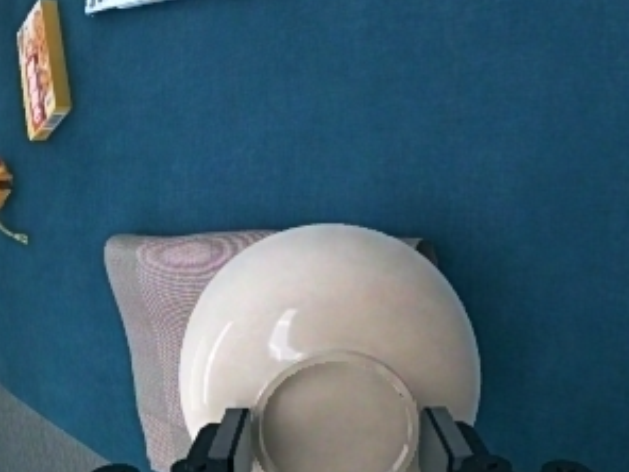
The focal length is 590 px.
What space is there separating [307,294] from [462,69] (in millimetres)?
178

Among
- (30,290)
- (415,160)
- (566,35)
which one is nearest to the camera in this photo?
(566,35)

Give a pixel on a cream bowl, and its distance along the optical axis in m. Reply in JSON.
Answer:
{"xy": [324, 398], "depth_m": 0.170}

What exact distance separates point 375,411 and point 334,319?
30mm

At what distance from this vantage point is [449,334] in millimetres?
182

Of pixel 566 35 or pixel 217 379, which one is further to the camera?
pixel 566 35

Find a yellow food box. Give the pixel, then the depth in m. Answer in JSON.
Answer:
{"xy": [37, 37], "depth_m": 0.593}

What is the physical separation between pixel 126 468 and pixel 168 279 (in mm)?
310

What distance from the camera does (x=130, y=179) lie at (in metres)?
0.505

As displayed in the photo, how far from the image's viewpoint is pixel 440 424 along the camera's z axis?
0.504 ft

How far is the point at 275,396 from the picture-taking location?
0.170m

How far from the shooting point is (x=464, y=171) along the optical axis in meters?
0.299

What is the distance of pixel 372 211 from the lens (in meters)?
0.338

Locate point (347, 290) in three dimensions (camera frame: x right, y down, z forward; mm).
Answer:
(10, 16, 177)

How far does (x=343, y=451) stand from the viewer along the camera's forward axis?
0.563 feet

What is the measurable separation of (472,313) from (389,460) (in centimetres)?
14.3

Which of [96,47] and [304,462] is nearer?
[304,462]

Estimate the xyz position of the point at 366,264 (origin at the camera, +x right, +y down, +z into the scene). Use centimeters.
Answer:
(1.6, 0.9, 18.6)

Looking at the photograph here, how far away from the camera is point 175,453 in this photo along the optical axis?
1.568ft
